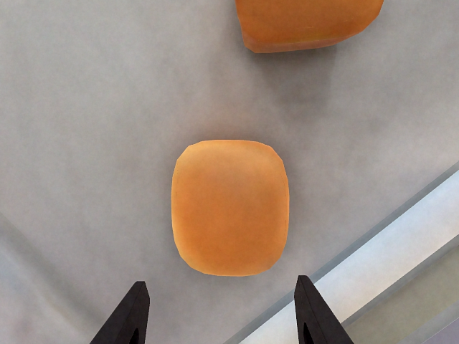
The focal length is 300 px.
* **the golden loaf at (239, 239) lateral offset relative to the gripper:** 0.7 cm to the right
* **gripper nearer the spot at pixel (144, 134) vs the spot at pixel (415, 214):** the spot at pixel (144, 134)
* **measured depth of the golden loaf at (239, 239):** 11.2 cm
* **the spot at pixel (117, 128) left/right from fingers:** 5.6 cm to the left
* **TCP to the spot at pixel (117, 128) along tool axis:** 7.5 cm
